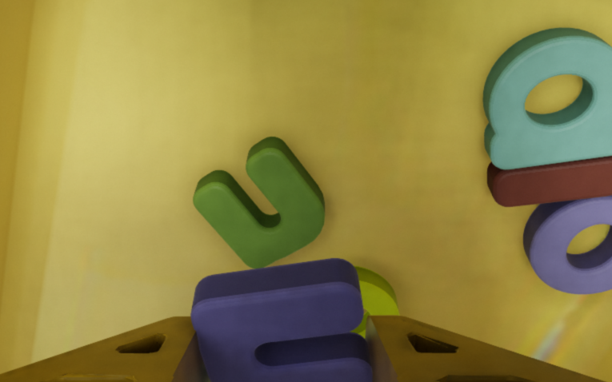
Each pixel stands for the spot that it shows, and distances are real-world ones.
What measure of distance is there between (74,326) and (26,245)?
0.089 ft

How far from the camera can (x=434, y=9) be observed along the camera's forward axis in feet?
0.38

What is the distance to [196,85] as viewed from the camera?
0.399 feet

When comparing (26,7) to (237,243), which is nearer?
(26,7)

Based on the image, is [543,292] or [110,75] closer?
[110,75]

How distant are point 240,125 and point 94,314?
0.210 ft

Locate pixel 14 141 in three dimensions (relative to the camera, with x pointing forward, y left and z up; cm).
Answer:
(11.8, 5.6, 1.0)

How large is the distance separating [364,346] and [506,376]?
0.079ft

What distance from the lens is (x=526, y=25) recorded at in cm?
11.6

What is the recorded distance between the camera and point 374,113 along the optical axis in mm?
124

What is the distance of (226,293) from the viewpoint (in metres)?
0.08

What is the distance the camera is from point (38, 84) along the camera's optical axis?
11.8 centimetres

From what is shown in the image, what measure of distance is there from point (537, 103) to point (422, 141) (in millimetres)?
22

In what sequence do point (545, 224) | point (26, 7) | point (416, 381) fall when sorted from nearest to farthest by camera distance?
point (416, 381) → point (26, 7) → point (545, 224)

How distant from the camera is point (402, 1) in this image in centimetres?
11.4

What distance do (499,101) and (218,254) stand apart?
0.07 m

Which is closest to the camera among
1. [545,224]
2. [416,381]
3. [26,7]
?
[416,381]

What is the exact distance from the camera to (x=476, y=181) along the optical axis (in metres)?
0.13

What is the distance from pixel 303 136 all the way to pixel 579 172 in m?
0.05

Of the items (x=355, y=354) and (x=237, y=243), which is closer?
(x=355, y=354)

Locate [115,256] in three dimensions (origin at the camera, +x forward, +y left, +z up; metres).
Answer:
(0.143, 0.044, -0.015)

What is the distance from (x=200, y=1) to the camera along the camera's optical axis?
114 millimetres

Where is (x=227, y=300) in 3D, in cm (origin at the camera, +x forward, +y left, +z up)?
(8.2, 1.0, -1.4)
